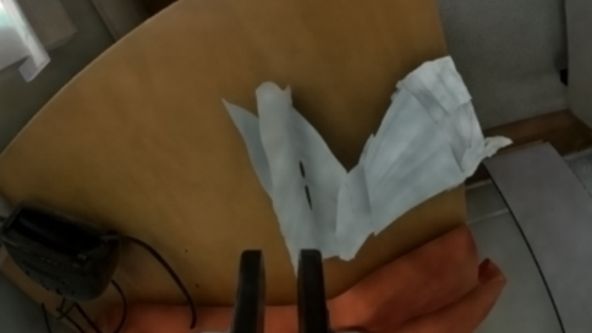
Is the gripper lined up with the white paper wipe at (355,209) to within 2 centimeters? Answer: no
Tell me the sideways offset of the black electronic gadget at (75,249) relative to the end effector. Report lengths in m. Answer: left 0.141 meters
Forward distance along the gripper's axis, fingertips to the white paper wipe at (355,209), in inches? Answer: 1.8 inches
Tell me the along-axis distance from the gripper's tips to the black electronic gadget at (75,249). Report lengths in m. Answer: 0.052 meters
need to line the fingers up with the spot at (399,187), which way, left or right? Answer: right
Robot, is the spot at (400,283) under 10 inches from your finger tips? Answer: yes
